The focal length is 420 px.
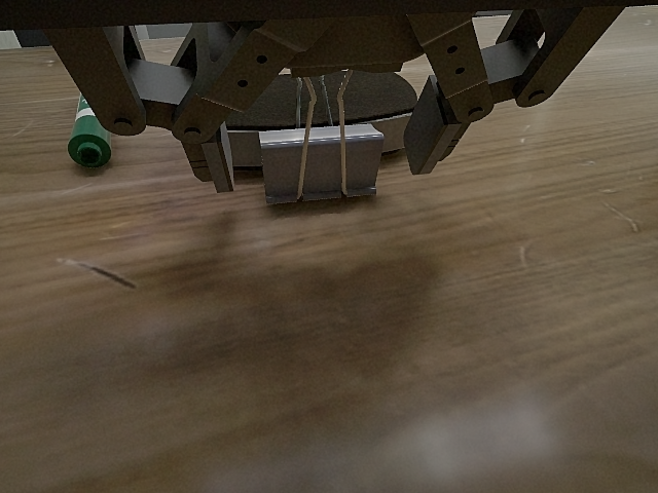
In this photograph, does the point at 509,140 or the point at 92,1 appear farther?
the point at 509,140

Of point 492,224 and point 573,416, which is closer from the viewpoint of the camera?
point 573,416

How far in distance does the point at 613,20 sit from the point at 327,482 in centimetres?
14.1

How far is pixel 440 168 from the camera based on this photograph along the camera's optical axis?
0.705 ft

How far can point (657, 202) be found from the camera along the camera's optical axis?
0.650 feet

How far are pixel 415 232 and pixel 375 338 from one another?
5.8cm

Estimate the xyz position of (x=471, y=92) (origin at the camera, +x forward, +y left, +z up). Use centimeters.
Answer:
(12.9, -4.4, 4.7)

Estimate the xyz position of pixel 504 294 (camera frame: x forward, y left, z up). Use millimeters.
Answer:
(155, -64, -18)

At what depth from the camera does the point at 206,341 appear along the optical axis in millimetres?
136

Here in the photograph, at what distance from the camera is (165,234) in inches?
6.82

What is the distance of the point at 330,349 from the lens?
0.445ft

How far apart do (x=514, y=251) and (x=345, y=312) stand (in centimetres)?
7.7

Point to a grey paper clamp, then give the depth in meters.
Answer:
(295, 152), 0.170 meters

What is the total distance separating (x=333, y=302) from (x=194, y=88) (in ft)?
0.271

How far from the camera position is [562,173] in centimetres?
21.5

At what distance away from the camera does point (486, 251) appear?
6.75 inches

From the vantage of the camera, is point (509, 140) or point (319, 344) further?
point (509, 140)

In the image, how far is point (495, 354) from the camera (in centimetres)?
13.6
